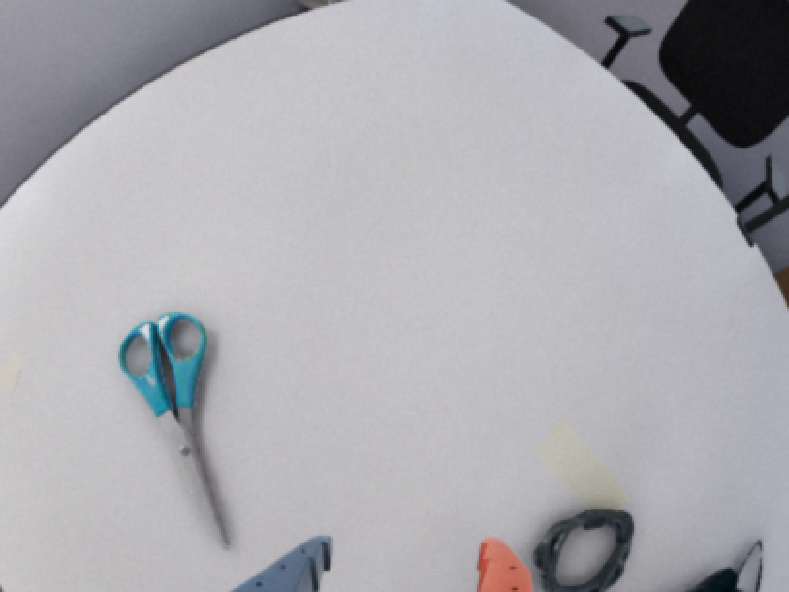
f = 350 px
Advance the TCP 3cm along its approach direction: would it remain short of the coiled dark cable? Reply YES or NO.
YES.
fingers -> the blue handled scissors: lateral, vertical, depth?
10.3cm to the left, then 1.0cm up, then 5.6cm forward.
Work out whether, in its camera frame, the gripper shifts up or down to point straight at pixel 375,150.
Up.
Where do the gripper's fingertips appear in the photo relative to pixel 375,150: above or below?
Below.
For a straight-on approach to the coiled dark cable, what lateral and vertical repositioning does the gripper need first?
14.0cm to the right, then 8.9cm down.
